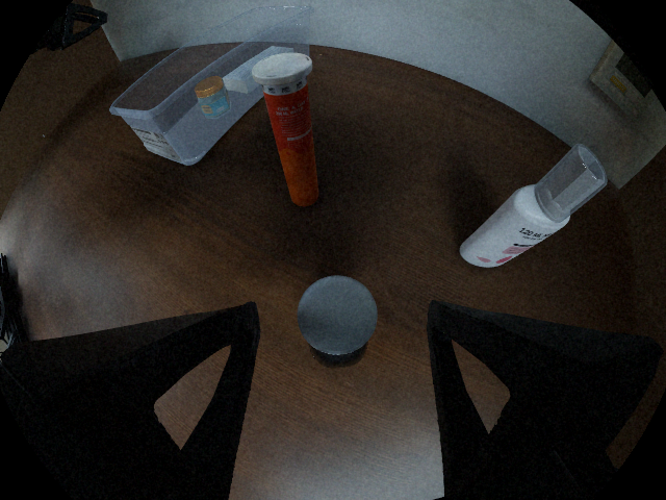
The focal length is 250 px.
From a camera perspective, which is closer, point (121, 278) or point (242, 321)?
point (242, 321)

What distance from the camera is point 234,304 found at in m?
0.199

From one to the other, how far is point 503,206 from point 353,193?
0.139 meters

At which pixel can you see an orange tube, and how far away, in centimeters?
[303,168], 18.1 centimeters

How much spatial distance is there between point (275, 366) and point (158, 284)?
14.3 cm

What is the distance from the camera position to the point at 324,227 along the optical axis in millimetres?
225

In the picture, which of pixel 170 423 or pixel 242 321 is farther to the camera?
pixel 170 423

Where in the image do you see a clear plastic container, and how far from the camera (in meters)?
(185, 125), 0.207 meters

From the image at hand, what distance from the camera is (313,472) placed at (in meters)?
0.146

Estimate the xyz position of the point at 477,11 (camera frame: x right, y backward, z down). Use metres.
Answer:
(0.213, -0.199, -0.352)

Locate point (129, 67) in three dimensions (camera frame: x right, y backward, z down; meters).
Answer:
(-0.668, -0.456, -0.600)

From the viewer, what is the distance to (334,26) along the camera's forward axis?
32.4 centimetres

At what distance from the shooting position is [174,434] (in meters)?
0.152

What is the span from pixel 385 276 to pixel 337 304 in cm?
12.7

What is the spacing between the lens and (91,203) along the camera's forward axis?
0.248m

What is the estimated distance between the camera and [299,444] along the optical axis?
15.6 centimetres

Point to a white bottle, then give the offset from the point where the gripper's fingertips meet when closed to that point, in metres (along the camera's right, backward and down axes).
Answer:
(489,239), offset (0.117, -0.073, -0.037)

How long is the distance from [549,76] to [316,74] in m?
0.389

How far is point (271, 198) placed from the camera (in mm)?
237

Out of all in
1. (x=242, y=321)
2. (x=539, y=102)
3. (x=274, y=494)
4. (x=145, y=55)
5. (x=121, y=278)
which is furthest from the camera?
(x=145, y=55)
